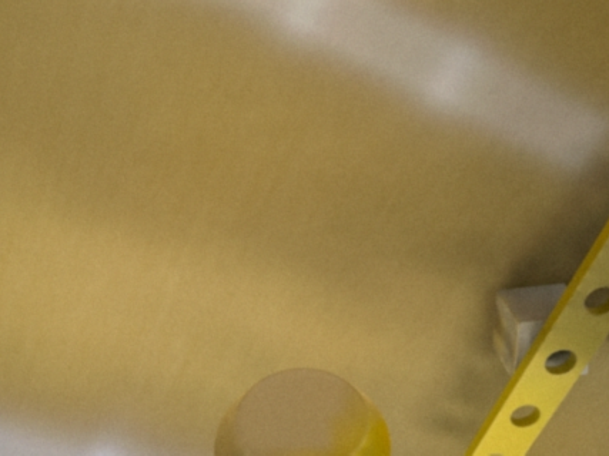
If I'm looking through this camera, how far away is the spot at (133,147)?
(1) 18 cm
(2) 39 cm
(1)
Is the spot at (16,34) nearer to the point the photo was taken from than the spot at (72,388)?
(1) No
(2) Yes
(2)
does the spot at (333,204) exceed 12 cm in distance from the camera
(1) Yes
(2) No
(1)
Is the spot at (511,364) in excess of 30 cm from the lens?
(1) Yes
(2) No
(2)
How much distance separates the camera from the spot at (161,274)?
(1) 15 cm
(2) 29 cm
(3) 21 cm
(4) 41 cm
(3)
